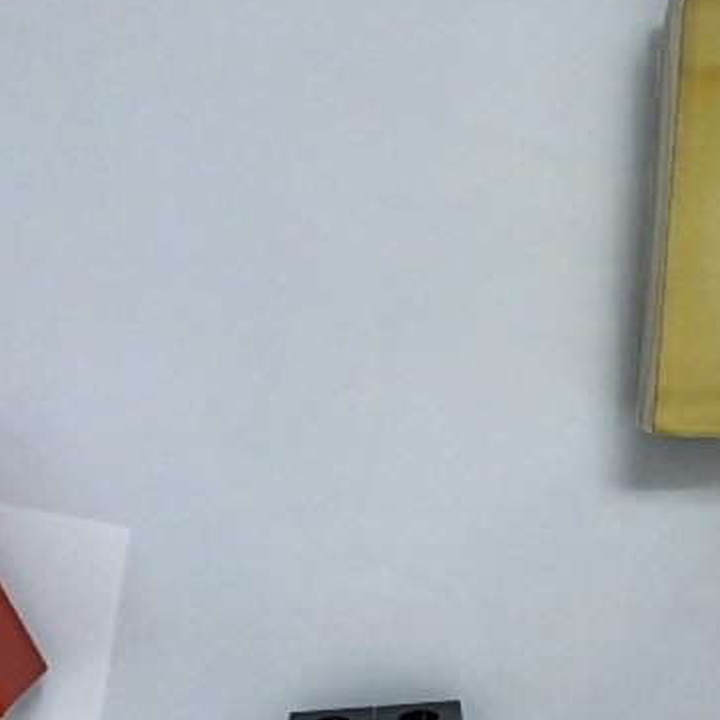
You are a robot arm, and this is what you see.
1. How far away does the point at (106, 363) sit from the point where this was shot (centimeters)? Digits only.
24.0
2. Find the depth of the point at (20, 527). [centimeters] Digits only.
24.2
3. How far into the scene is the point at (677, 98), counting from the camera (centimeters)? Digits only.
21.5
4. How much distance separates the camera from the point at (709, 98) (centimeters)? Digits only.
21.4
